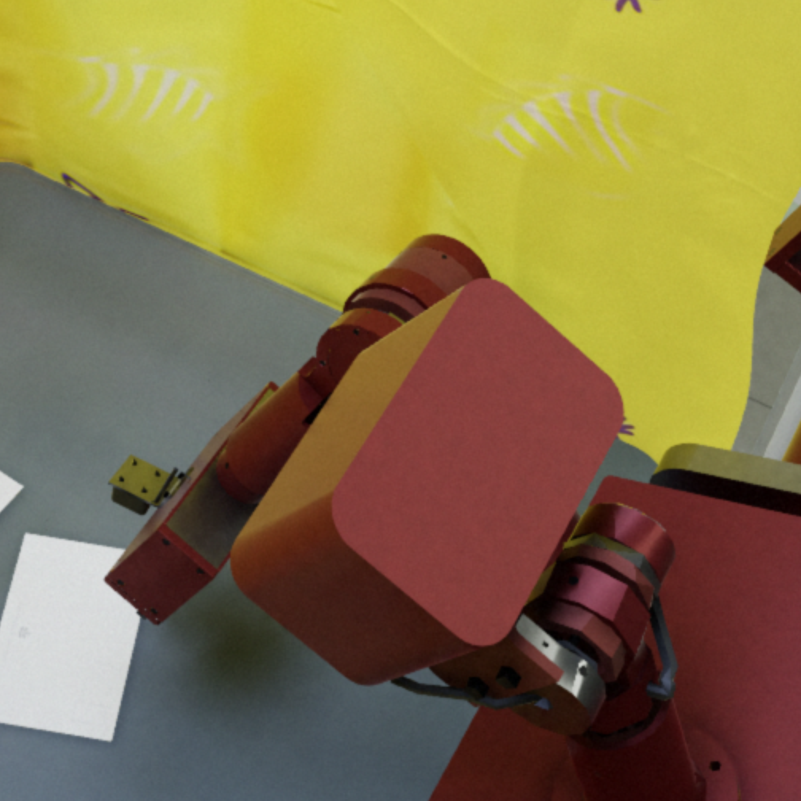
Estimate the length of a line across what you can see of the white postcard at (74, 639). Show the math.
True size ≈ 9.2 cm
Edge pixels: (0, 622), (131, 653)
Size in the image = sqrt((131 - 0)^2 + (653 - 622)^2) = 135 px
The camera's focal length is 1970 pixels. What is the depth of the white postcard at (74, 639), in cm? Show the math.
Distance = focal length * true size / size in the image = 1970 * 9.2 / 135 = 134.3 cm
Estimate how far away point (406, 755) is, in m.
1.309
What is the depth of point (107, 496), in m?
1.402
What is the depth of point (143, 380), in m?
1.460
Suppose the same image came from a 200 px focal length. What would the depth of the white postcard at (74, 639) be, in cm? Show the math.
Distance = focal length * true size / size in the image = 200 * 9.2 / 135 = 13.6 cm
